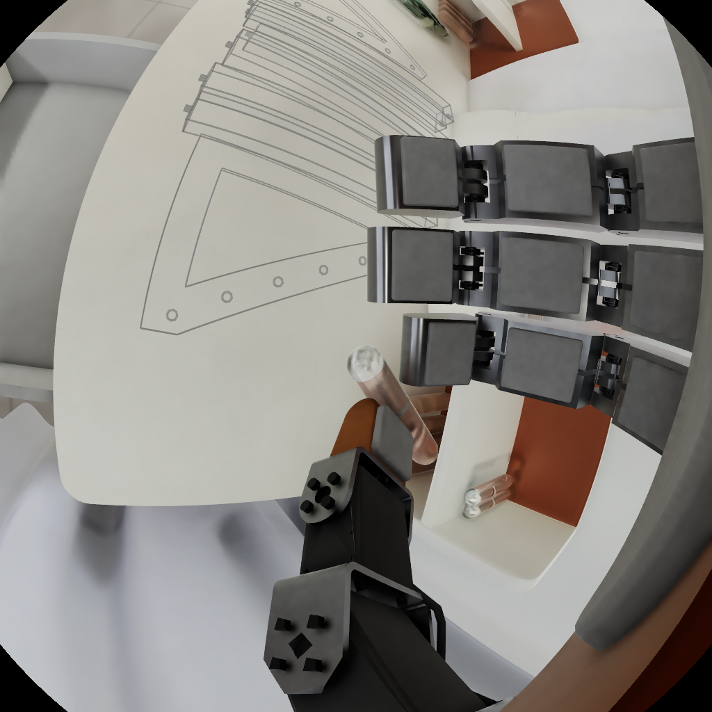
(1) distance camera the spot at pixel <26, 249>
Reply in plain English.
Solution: Looks like 6.6 inches.
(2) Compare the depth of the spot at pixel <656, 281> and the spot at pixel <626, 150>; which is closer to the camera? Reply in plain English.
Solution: I'd say the spot at pixel <656, 281>.
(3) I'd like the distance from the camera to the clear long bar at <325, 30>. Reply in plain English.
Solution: 7.4 inches from the camera.
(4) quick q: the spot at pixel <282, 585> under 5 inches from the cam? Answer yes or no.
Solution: Yes.
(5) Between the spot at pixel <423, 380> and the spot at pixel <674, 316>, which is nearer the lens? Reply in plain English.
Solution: I'd say the spot at pixel <674, 316>.
